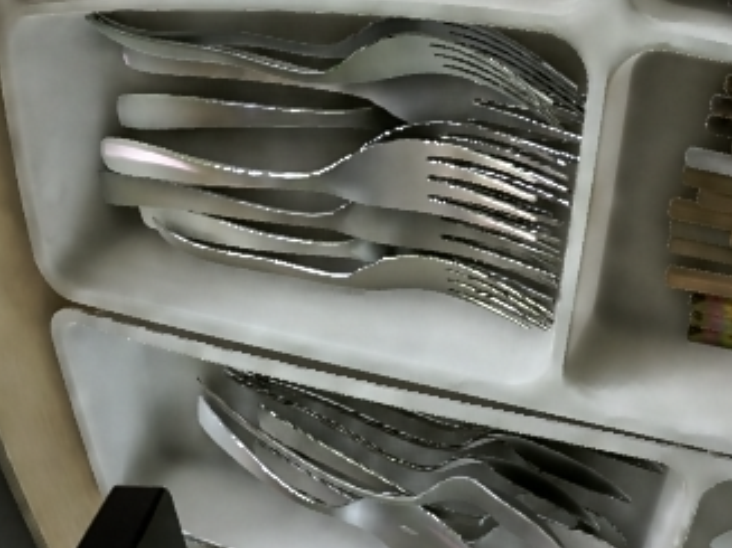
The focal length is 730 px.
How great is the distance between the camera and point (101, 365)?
0.34 metres

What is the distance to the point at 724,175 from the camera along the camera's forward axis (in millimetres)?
214

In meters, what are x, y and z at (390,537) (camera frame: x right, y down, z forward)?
(0.010, 0.120, 0.319)

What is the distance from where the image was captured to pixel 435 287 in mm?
273

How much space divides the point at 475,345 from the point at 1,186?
0.20m

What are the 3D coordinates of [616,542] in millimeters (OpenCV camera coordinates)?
(109, 117, 293)

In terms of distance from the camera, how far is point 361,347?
0.25 meters

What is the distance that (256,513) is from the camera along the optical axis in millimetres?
357

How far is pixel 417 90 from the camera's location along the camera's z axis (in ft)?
0.78

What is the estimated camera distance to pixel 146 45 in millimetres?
260

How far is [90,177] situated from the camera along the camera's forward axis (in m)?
0.31

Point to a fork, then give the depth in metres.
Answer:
[395,224], 0.259 metres

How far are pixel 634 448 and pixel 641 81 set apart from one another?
11.9 centimetres

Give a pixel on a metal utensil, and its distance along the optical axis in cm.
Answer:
[345, 466], 32.8 cm

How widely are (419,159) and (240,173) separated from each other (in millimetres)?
62

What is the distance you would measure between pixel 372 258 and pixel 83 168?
0.14 m
